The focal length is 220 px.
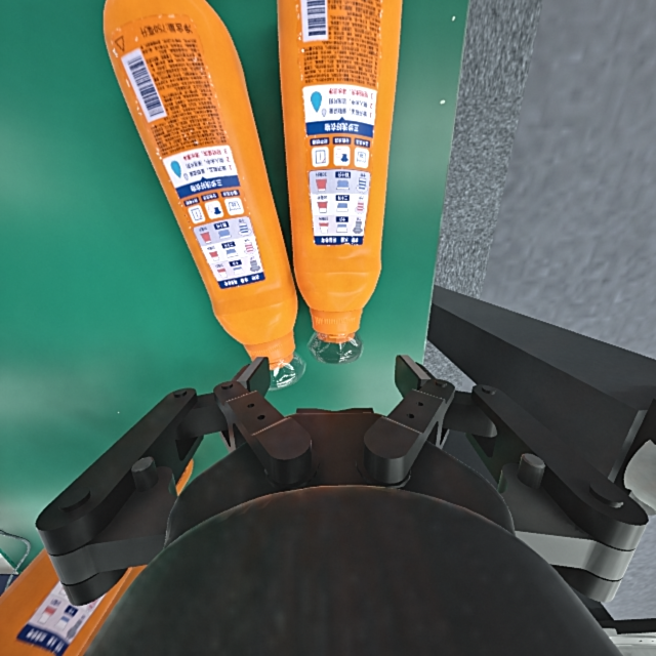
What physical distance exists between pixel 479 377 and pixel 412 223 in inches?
17.39

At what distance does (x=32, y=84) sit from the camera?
0.663 feet

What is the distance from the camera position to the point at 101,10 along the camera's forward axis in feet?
0.61

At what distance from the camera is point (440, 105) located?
208 millimetres

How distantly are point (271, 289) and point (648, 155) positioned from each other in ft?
5.33

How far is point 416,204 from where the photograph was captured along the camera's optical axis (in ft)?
0.77

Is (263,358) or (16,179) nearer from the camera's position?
(263,358)

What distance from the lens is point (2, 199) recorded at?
233 millimetres

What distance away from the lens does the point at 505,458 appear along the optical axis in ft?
0.25

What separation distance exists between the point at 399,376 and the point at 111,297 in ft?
1.12

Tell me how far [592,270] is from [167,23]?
160.8 centimetres

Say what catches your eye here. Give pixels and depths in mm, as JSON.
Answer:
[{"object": "orange bottle", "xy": [346, 117], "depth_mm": 155}]

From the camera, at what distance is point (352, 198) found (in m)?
0.17

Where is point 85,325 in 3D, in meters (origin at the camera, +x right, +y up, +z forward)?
(-0.308, 0.003, 0.281)

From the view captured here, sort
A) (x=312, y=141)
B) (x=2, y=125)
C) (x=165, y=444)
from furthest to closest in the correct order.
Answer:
(x=2, y=125)
(x=312, y=141)
(x=165, y=444)

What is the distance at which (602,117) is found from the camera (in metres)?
0.84

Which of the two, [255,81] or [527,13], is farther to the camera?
[527,13]

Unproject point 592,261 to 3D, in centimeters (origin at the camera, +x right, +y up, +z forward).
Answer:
(122.0, 30.4, 101.7)
